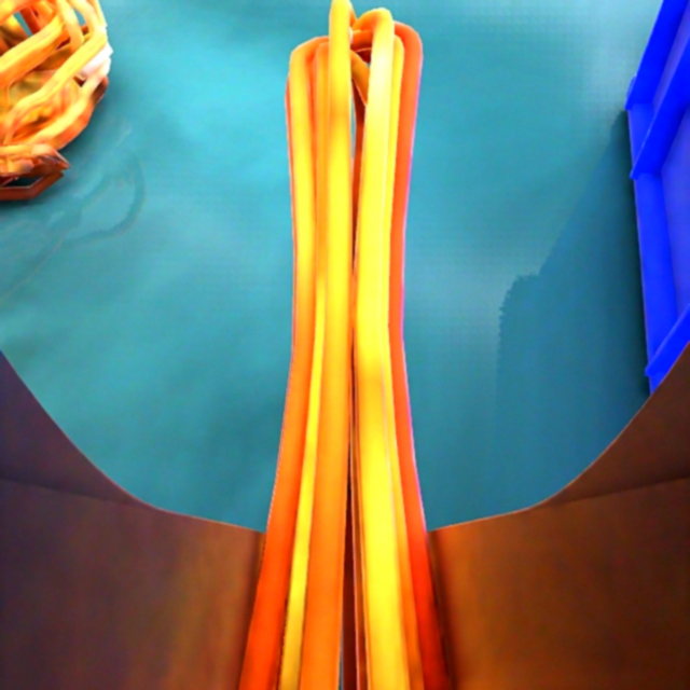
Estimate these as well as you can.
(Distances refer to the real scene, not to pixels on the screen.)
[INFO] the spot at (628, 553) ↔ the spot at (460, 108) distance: 0.279 m
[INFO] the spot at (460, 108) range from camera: 0.286 m
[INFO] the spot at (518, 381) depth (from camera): 0.207 m
